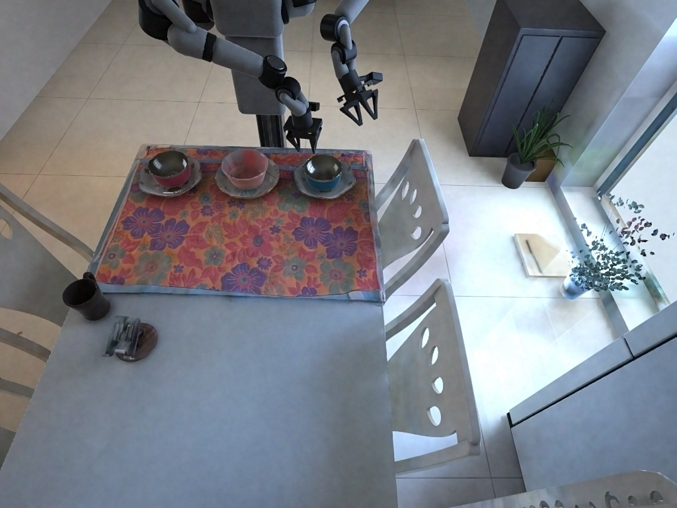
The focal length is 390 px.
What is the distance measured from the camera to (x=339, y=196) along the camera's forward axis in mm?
1248

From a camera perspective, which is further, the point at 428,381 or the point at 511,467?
the point at 511,467

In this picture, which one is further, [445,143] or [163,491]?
[445,143]

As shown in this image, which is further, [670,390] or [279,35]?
[279,35]

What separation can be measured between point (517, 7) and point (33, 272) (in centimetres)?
245.5

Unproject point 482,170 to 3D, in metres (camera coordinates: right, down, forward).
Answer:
(0.923, -0.537, 2.481)

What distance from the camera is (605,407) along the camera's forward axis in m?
1.035

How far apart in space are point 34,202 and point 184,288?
1772 mm

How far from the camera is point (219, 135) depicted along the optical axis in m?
2.581

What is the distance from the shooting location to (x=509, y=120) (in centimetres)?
230.4

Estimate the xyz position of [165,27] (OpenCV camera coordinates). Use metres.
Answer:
(-0.403, -0.528, 0.902)

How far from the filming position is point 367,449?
2.709ft

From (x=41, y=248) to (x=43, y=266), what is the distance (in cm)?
5.6

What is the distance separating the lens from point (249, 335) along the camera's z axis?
0.967m

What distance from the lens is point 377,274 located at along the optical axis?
3.537 feet

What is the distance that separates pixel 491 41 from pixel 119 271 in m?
2.275

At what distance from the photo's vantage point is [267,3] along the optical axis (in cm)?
106.2
